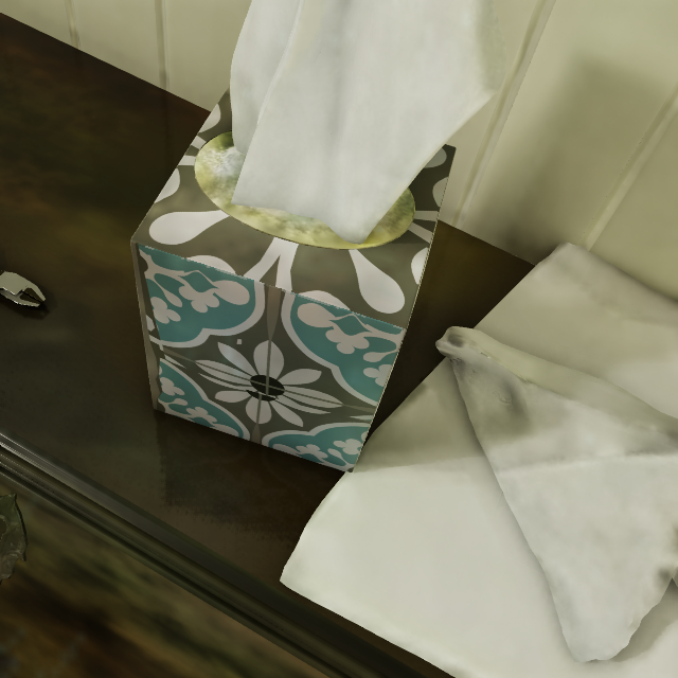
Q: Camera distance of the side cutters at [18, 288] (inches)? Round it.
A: The side cutters at [18, 288] is at a depth of 15 in.
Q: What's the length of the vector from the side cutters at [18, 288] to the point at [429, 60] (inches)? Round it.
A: The side cutters at [18, 288] and the point at [429, 60] sit about 11 in from each other.
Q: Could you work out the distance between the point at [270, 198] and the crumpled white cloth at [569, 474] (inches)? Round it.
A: In the real scene, the point at [270, 198] and the crumpled white cloth at [569, 474] are separated by 8 in, point to point.
